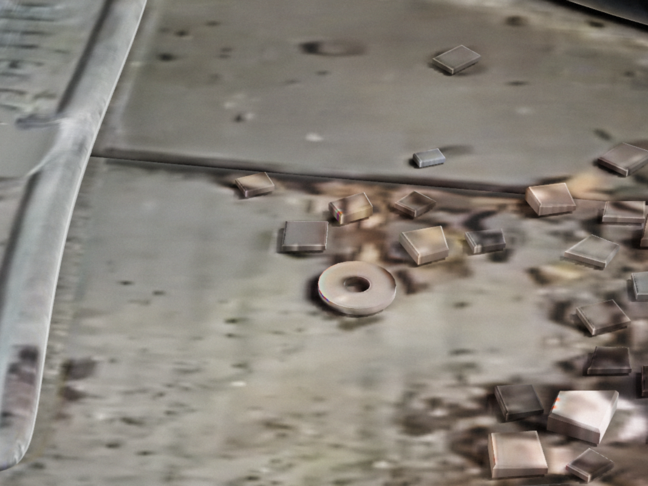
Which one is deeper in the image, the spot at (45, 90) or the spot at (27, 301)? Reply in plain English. The spot at (45, 90).
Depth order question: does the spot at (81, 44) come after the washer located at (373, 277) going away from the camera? yes
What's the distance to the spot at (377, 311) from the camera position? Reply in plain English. 49.2 cm or so.
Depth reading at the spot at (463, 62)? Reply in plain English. 57.7 cm, roughly.
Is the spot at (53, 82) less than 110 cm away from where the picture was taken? yes
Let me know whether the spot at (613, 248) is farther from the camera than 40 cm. yes
